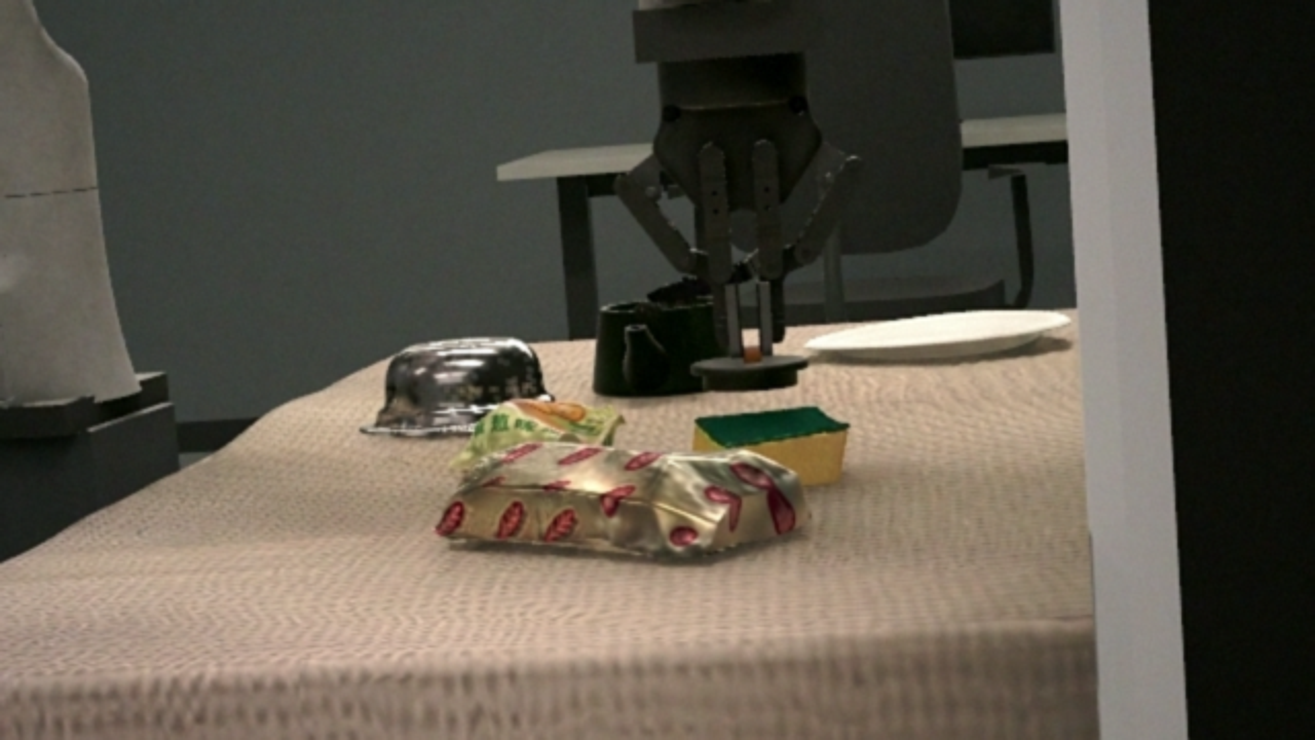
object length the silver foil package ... 0.16 m
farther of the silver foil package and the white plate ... the white plate
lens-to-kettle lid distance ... 1.47 m
